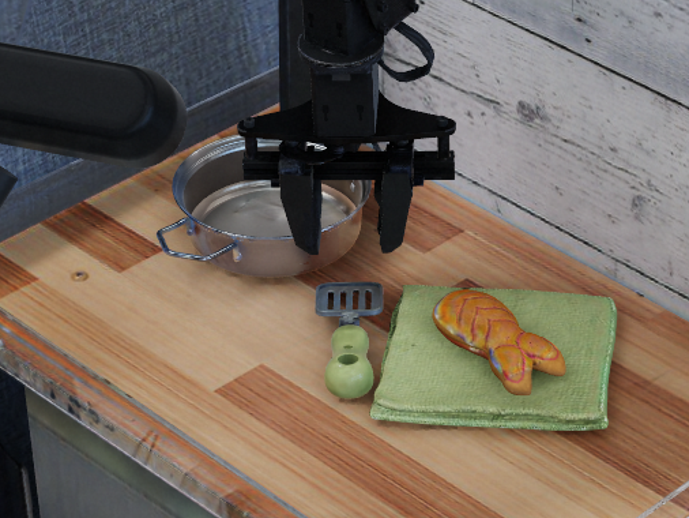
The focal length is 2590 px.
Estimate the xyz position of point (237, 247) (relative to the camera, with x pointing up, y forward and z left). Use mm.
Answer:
(6, 1305, 54)

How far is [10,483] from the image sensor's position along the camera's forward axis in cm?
153.4

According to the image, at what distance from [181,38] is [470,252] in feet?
0.817

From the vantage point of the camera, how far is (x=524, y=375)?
4.006ft

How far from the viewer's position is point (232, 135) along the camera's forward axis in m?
1.373

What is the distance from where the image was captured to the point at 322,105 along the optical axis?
1222mm

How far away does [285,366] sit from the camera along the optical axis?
1261mm

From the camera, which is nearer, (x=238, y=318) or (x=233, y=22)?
(x=238, y=318)

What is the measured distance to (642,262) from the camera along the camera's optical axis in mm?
1287

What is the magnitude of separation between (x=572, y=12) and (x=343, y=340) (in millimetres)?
192

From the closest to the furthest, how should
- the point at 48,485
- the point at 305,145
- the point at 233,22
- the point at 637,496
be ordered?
the point at 637,496 < the point at 305,145 < the point at 48,485 < the point at 233,22

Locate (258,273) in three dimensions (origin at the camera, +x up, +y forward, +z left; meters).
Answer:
(-0.007, 1.315, 0.044)

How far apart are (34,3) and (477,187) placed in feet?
0.846

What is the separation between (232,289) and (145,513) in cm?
12.1

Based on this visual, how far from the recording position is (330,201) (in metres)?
1.375

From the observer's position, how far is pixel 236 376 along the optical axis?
1.255 meters

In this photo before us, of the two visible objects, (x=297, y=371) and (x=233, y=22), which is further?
(x=233, y=22)

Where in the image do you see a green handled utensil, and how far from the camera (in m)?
(353, 338), 1.252 m
